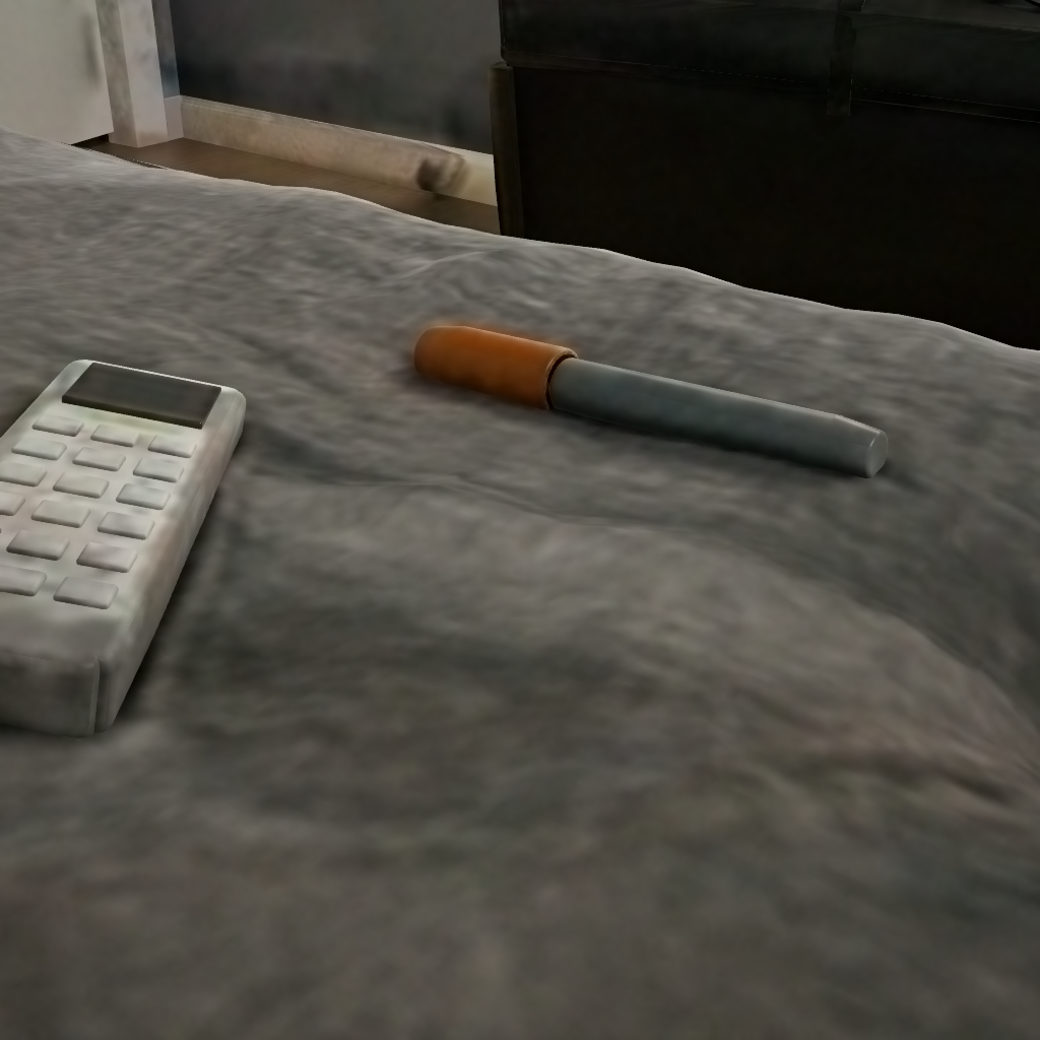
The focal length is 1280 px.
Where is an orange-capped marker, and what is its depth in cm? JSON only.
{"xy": [595, 381], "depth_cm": 34.3}
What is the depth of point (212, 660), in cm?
24.5
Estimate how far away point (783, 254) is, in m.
1.468
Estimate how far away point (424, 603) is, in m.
0.261
